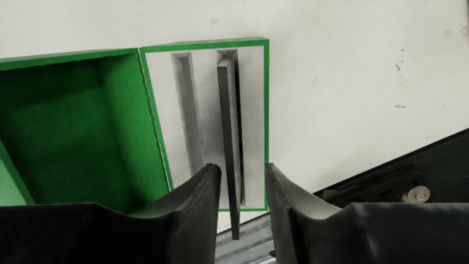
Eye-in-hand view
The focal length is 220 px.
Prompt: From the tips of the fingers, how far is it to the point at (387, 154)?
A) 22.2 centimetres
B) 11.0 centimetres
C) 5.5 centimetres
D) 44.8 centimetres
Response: A

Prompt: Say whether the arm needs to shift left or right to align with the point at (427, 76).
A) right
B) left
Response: A

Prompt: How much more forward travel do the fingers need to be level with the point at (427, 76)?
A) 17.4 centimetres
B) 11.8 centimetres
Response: B

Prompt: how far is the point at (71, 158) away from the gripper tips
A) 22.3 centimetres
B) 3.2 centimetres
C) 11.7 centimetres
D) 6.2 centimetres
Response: C

